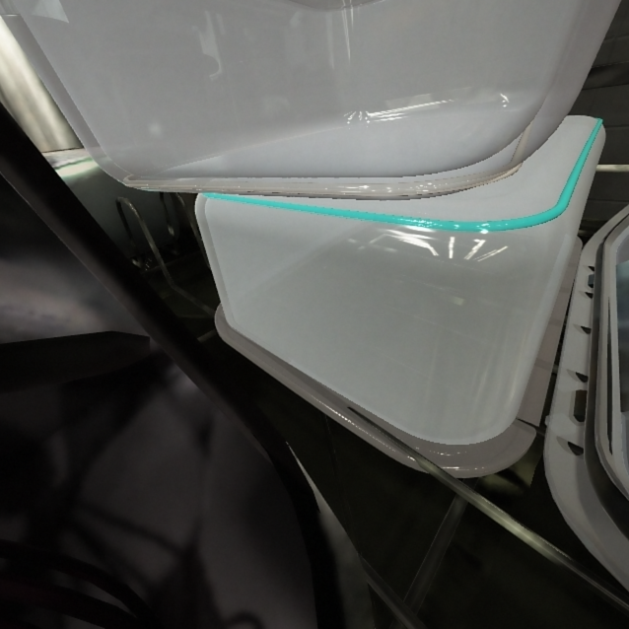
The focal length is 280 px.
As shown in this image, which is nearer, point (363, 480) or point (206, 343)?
point (363, 480)

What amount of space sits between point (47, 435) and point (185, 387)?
0.036 m

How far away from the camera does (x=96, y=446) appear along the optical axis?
0.223ft

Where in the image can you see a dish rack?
(423, 577)

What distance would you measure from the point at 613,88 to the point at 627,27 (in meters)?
0.031

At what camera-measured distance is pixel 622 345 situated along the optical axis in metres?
0.084

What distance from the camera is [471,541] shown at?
0.265 feet

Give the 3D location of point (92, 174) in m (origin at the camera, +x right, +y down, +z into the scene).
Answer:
(-0.141, -0.089, 0.177)

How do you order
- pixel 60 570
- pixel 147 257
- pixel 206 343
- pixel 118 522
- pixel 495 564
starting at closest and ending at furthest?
pixel 60 570 < pixel 118 522 < pixel 495 564 < pixel 206 343 < pixel 147 257

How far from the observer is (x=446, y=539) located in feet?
0.208

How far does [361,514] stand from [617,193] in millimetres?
291

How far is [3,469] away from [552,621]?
5.33 inches

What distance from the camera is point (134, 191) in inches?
7.47

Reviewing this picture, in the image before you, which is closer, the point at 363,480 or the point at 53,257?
the point at 53,257

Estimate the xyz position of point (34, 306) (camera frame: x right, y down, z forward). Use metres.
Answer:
(-0.061, -0.002, 0.061)

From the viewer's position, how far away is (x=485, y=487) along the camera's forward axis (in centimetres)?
9.1

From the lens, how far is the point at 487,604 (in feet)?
0.229

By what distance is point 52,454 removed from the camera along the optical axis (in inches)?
2.70
